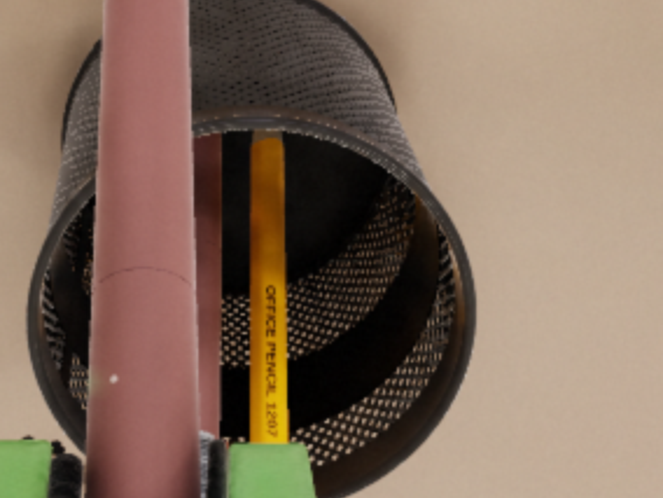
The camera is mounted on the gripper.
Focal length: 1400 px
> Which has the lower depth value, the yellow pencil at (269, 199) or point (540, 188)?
The yellow pencil at (269, 199).
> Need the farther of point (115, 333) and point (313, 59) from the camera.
Point (313, 59).
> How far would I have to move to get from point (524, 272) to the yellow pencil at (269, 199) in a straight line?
3.6 inches.
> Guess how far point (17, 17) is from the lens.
12.8 inches.
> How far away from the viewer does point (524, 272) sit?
14.5 inches.
